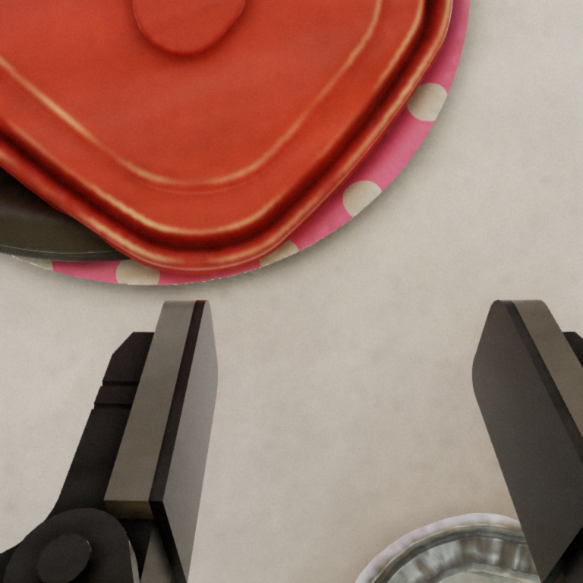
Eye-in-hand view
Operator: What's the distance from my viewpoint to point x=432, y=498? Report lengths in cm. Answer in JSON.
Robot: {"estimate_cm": 20.1}
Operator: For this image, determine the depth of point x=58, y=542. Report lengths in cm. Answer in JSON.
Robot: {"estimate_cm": 5.4}
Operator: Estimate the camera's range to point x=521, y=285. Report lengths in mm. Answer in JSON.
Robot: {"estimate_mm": 208}
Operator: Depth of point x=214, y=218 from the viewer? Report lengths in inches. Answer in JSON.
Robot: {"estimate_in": 6.8}
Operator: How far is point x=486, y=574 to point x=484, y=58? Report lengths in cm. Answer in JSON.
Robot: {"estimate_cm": 19.7}
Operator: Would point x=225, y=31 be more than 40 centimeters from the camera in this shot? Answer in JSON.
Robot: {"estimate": false}
